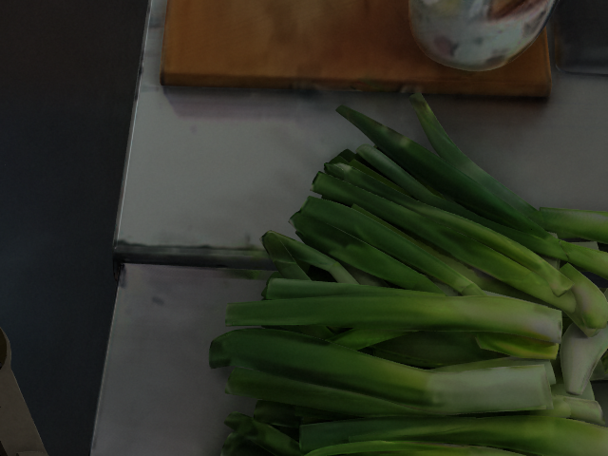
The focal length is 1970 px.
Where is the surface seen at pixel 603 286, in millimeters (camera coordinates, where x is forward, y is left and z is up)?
(1558, -237, -46)

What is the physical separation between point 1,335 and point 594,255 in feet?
1.91

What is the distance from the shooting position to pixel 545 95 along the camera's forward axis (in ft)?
5.53

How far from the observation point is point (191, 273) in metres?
1.53

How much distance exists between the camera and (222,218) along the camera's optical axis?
5.168 feet

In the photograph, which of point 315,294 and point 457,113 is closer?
point 315,294

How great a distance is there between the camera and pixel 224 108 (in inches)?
65.76

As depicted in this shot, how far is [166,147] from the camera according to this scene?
5.361 ft

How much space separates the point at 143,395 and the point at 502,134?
0.41m

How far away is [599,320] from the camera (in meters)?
1.41

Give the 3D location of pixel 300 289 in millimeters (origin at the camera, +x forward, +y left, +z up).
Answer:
(1378, 2, -43)

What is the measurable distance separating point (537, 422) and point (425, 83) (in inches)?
17.15

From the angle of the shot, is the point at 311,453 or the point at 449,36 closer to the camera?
the point at 311,453

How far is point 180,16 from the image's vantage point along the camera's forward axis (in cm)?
173.0

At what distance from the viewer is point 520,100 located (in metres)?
1.69

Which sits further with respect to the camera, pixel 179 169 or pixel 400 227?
pixel 179 169

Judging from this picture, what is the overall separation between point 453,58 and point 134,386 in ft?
1.33
